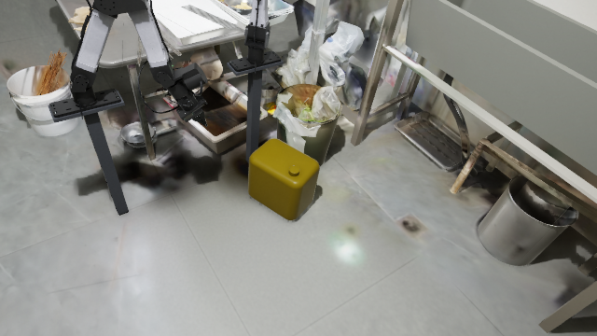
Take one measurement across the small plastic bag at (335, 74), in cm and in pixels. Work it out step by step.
Real size: about 11.2 cm
Edge pixels: (322, 72), (345, 76)
Apparent size = sqrt((345 - 322)^2 + (76 - 72)^2) = 23 px
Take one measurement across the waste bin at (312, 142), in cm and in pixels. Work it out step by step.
Real size: about 28.4 cm
Edge pixels: (276, 108), (334, 128)
Apparent size = sqrt((334 - 276)^2 + (128 - 108)^2) = 61 px
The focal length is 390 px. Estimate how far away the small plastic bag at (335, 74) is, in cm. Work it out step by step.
Distance from the camera = focal length * real size / apparent size = 390 * 11.2 / 23 = 189.9 cm
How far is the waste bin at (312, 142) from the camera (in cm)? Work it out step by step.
Distance from the camera = focal length * real size / apparent size = 390 * 28.4 / 61 = 181.6 cm
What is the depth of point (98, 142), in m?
1.35
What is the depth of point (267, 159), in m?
1.61
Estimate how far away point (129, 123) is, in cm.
194.9
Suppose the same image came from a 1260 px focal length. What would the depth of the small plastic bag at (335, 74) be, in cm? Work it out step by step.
Distance from the camera = focal length * real size / apparent size = 1260 * 11.2 / 23 = 613.6 cm
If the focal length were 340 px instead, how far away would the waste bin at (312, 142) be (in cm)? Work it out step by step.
Distance from the camera = focal length * real size / apparent size = 340 * 28.4 / 61 = 158.3 cm
